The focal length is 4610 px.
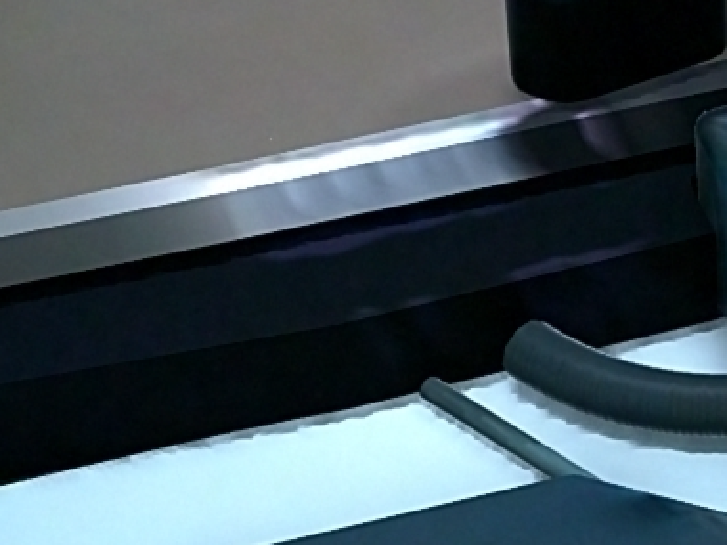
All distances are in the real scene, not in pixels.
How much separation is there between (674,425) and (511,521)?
0.141 ft

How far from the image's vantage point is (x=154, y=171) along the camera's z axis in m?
0.723

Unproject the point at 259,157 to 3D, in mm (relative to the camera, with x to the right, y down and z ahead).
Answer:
(-16, -18, 723)

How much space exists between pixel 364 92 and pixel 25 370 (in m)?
0.072

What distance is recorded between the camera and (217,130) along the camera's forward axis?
729mm

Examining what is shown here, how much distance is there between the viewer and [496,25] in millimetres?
743

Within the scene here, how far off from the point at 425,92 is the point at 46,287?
0.068 metres

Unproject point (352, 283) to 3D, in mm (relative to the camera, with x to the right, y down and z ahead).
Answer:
(-2, 2, 717)

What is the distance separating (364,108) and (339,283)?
3.1cm

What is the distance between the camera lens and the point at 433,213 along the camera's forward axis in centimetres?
72.8

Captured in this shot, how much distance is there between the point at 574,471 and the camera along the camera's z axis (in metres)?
0.702

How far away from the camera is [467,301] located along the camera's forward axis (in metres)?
0.715

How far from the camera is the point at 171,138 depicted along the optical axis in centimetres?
72.9

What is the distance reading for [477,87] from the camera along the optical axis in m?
0.732

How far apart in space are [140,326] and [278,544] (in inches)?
2.14

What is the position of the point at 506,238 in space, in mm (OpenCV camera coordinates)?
(22, -5, 722)

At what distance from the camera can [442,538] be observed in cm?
67.3
